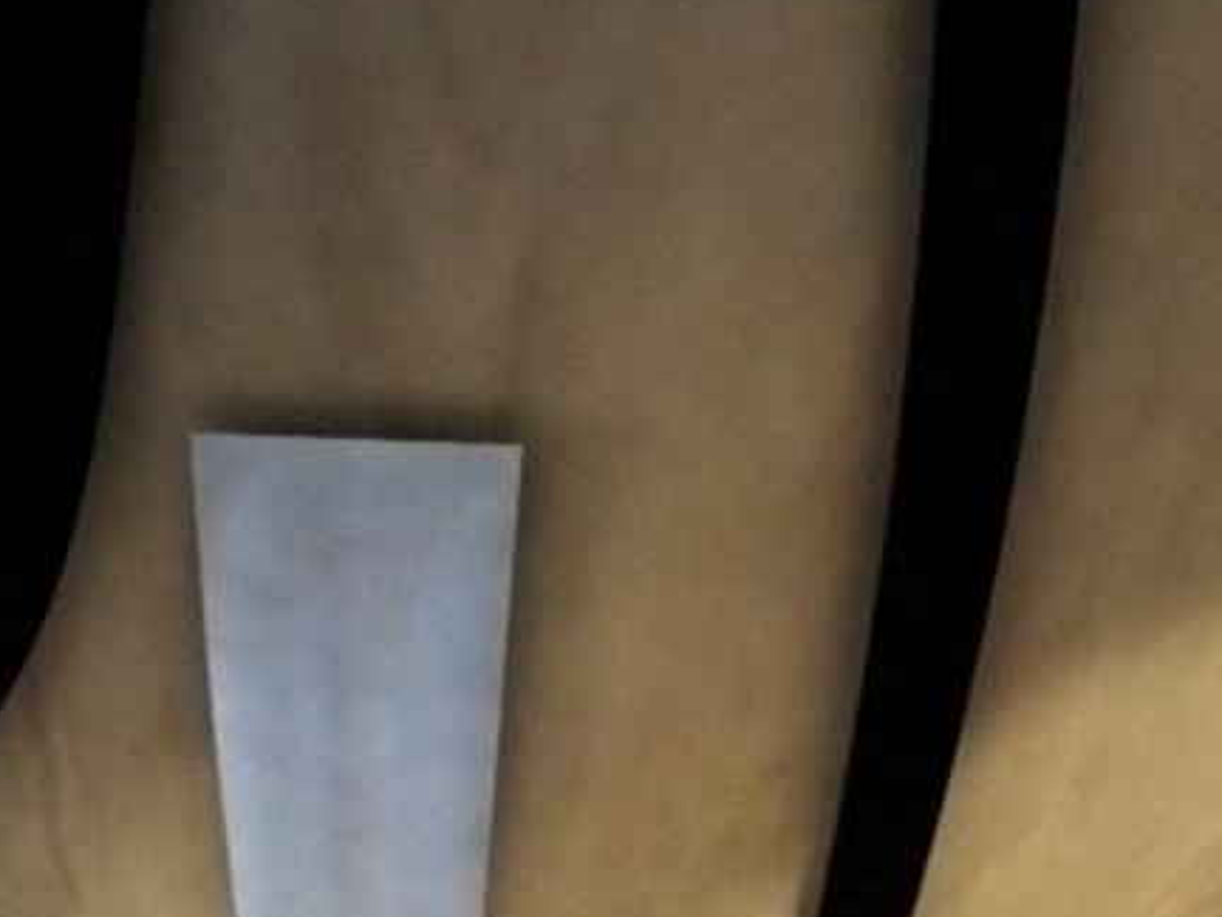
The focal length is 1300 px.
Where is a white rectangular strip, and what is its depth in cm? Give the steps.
Pixel: (332, 740)
Edge pixels: (215, 724), (497, 735)
Apparent span = sqrt((497 - 215)^2 + (735 - 724)^2) = 282 px
Actual span ≈ 3.0 cm
Distance = focal length * actual span / apparent span = 1300 * 3.0 / 282 = 13.8 cm
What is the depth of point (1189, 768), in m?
0.146
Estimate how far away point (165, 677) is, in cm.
13.3
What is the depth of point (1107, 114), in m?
0.105
